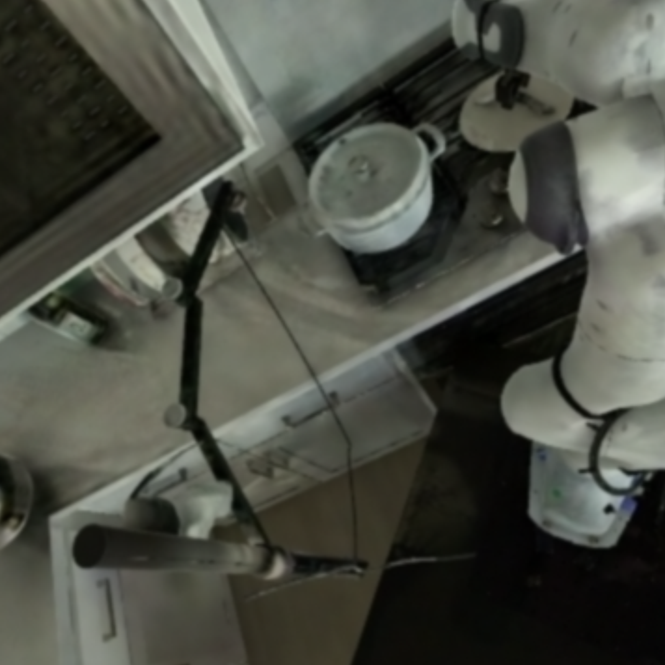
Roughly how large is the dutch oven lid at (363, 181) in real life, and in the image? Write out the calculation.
Real size: about 23.6 cm
Endpoints: (320, 225), (413, 132)
Size in pixels = sqrt((413 - 320)^2 + (225 - 132)^2) = 132 px
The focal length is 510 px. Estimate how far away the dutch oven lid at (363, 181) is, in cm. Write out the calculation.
Depth = focal length * real size / size in pixels = 510 * 23.6 / 132 = 91.2 cm
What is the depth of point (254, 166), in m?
1.355
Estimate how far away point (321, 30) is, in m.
1.108
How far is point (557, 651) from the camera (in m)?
0.900
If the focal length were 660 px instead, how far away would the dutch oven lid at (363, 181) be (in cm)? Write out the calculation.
Depth = focal length * real size / size in pixels = 660 * 23.6 / 132 = 118.0 cm
